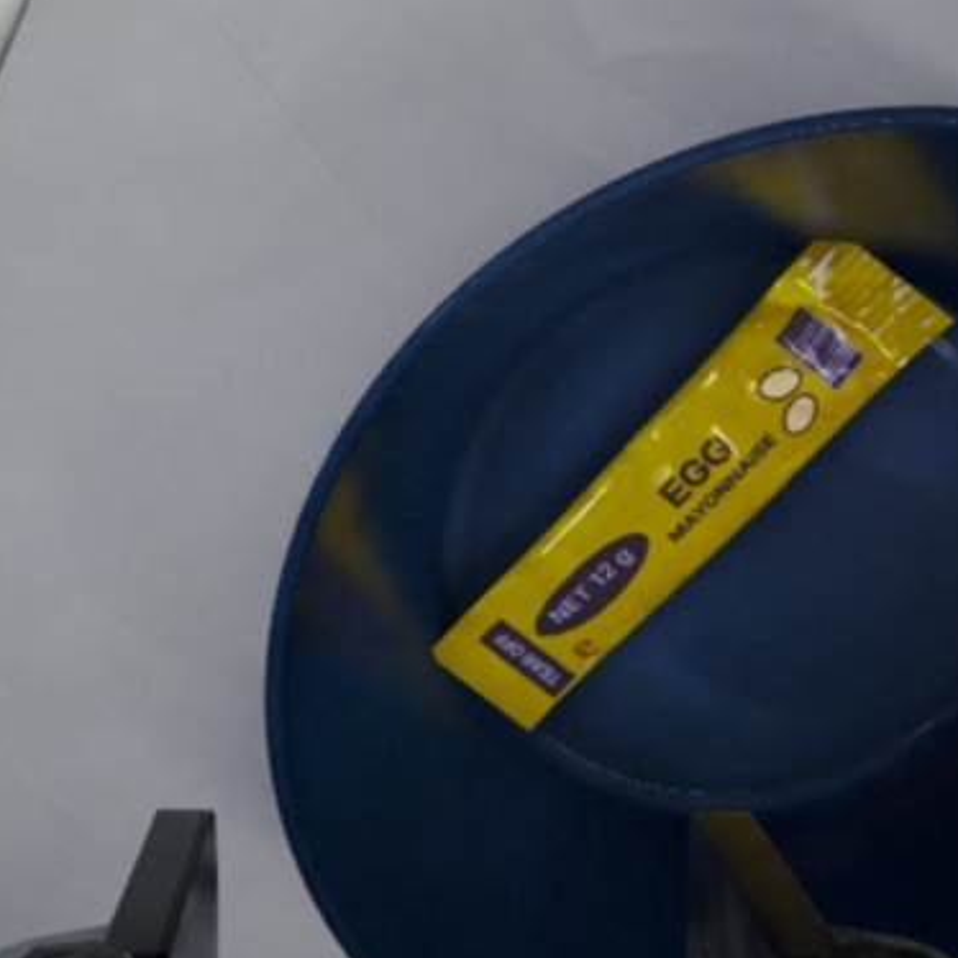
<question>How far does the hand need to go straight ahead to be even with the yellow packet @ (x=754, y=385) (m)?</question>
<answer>0.090 m.</answer>
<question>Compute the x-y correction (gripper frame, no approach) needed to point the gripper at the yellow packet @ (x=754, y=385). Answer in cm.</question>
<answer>Right by 5.8 cm / up by 5.2 cm.</answer>
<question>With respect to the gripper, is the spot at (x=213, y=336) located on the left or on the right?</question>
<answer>Left.</answer>
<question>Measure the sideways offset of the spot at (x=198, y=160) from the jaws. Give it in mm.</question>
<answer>Left by 40 mm.</answer>
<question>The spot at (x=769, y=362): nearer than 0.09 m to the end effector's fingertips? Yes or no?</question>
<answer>No.</answer>
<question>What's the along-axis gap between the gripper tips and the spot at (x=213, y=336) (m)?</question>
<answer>0.100 m.</answer>
